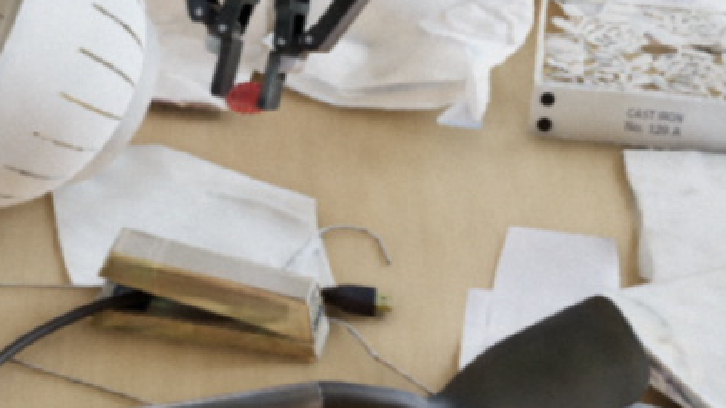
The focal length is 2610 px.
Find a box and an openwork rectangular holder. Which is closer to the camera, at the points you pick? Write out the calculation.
Box: at (247, 292), depth ≈ 151.8 cm
Openwork rectangular holder: at (674, 116), depth ≈ 172.3 cm
Compare the depths: 151.8 < 172.3
Answer: box
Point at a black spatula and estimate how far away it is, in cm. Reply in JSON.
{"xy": [556, 367], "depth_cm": 147.0}
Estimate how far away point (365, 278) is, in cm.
160.0
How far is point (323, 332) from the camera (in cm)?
153.9
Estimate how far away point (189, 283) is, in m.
1.524
